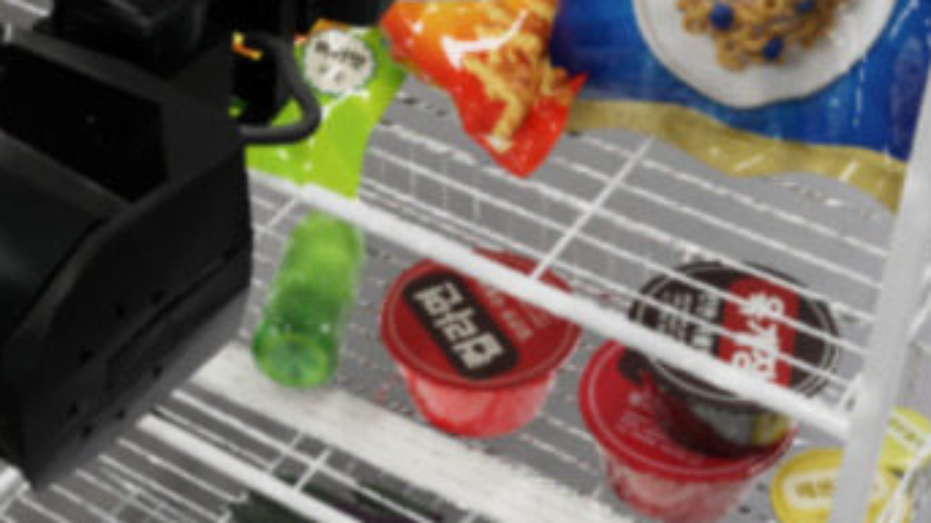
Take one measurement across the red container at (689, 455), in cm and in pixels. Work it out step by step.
Real size ≈ 11.7 cm
Opposite edges: (580, 405), (756, 486)
Apparent size = √((756 - 580)² + (486 - 405)²) = 194 px
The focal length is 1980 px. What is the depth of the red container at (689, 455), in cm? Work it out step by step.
Distance from the camera = focal length × real size / apparent size = 1980 × 11.7 / 194 = 119.4 cm
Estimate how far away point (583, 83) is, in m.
1.077
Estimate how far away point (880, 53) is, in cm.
100.0
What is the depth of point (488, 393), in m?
1.244
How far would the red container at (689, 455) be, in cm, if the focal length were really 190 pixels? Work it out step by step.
Distance from the camera = focal length × real size / apparent size = 190 × 11.7 / 194 = 11.5 cm
